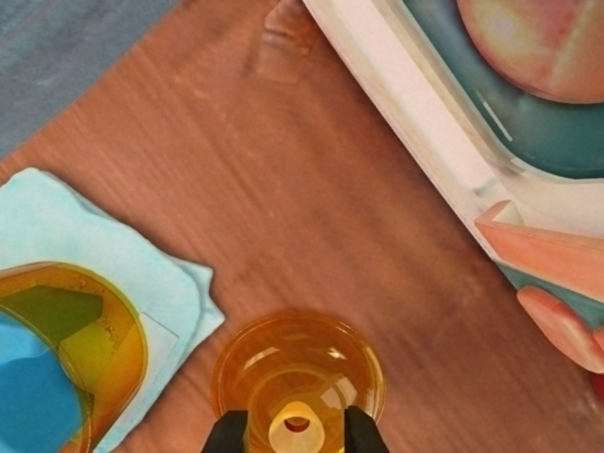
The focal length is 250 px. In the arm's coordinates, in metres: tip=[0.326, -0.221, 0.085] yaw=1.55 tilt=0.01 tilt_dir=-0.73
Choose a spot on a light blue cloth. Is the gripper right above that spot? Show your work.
Light blue cloth: pixel (139, 267)
Going straight down, the gripper lands at: (297, 416)
Offset right in the image ≈ -0.071 m
Offset up in the image ≈ 0.068 m
Image right, in the arm's axes = (cos(yaw), sin(yaw)) = (cos(1.55), sin(1.55)) = (0.021, 1.000)
Image up, in the arm's axes = (-sin(yaw), cos(yaw)) = (-1.000, 0.021)
Move = offset right × image right + offset up × image up = -0.071 × (0.021, 1.000) + 0.068 × (-1.000, 0.021) = (-0.069, -0.070) m
New position = tip + move = (0.326, -0.221) + (-0.069, -0.070) = (0.257, -0.291) m
Distance to move = √((-0.069)² + (-0.070)²) = 0.098 m
Lined up (within 0.02 m)? 0.098 ≥ 0.02, so no
